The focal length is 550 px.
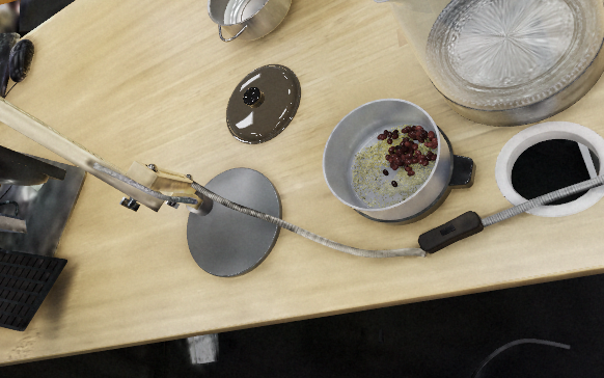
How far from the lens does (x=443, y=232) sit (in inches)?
23.12

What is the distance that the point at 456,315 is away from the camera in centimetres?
135.7

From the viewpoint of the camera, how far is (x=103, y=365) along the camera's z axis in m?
1.49

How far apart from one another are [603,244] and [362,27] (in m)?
0.36

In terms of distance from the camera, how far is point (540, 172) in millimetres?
1372

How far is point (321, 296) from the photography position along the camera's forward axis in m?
0.65

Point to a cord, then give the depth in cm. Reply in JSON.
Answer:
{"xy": [431, 240], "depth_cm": 59.2}

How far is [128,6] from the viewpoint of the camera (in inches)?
40.09

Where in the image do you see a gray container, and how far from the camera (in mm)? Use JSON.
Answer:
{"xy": [384, 112], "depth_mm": 639}

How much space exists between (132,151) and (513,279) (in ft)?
1.92

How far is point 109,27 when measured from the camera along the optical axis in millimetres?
1029

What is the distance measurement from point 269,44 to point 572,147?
840 mm

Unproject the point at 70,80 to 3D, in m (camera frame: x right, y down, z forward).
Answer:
(-0.467, -0.219, 1.042)

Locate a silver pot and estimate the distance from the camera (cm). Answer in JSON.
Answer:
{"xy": [241, 5], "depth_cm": 85.3}

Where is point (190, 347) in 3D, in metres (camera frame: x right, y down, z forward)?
(-0.345, 0.481, 1.664)

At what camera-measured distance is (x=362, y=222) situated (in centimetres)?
65.0

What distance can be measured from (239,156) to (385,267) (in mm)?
259

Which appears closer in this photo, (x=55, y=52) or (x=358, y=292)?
(x=358, y=292)

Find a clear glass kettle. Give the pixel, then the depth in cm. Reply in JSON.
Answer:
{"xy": [492, 17], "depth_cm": 45.2}
